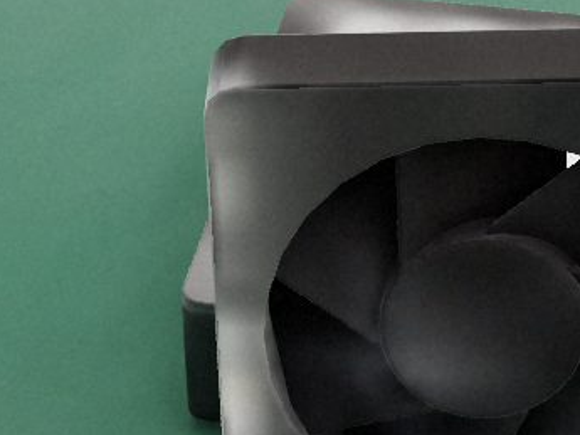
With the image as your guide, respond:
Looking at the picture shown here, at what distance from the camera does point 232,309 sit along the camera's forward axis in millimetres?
424

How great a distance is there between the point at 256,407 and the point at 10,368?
0.218ft

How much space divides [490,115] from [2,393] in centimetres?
9.8

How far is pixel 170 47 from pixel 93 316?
3.31 inches

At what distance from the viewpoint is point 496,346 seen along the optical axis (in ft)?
1.399

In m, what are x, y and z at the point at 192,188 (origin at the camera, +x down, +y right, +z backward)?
(-0.004, -0.014, -0.531)

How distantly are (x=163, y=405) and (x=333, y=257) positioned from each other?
0.060m

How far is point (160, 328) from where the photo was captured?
0.496 meters

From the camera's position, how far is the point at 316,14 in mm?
538

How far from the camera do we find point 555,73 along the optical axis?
16.18 inches

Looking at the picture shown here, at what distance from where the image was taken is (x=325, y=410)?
17.06 inches

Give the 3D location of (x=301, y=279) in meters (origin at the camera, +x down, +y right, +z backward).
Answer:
(0.007, 0.001, -0.425)

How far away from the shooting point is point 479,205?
42.3 cm

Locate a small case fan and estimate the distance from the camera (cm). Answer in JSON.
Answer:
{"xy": [468, 293], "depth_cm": 42.3}

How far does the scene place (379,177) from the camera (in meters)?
0.425
